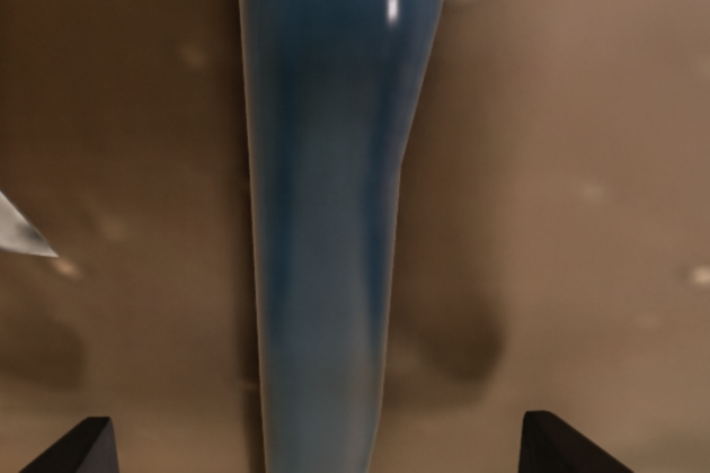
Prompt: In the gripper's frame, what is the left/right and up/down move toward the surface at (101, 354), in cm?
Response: 2.6 cm to the left / 0.9 cm up

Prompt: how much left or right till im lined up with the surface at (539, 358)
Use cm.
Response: 2.7 cm to the right

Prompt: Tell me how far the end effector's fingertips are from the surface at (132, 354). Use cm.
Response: 2.5 cm

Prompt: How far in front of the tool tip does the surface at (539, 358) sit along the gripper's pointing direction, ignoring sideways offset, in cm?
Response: 0.8 cm

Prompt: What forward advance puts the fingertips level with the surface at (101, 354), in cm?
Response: 0.7 cm

